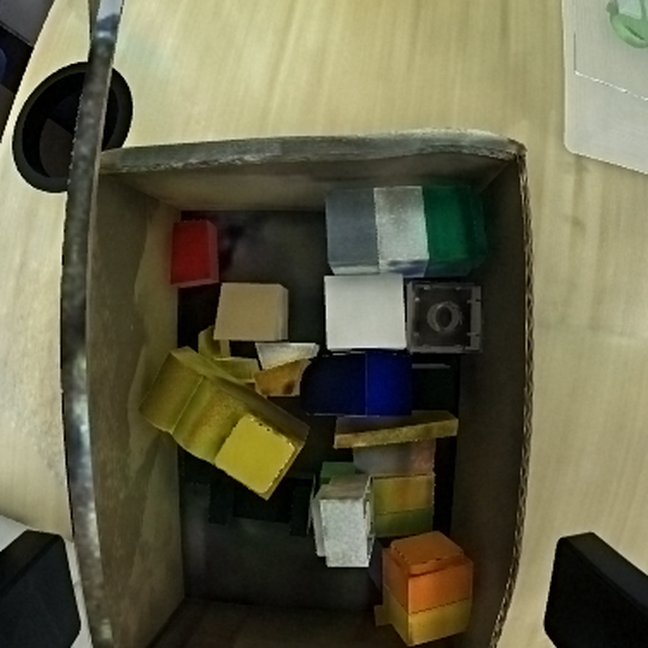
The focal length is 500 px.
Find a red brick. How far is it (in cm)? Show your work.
Location: (199, 238)
Edges: (194, 221), (194, 286)
Size in pixels = 286 - 221 = 65 px
Physical size ≈ 3.4 cm
Depth = focal length * physical size / size in pixels = 500 * 3.4 / 65 = 26.2 cm
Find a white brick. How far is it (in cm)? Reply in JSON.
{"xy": [338, 505], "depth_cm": 19.2}
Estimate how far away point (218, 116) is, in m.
0.283
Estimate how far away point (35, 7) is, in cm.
68.6
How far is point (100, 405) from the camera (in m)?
0.183
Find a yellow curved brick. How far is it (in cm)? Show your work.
Location: (262, 454)
Edges: (155, 377), (289, 465)
Size in pixels = sqrt((289 - 155)^2 + (465 - 377)^2) = 160 px
Physical size ≈ 6.8 cm
Depth = focal length * physical size / size in pixels = 500 * 6.8 / 160 = 21.2 cm
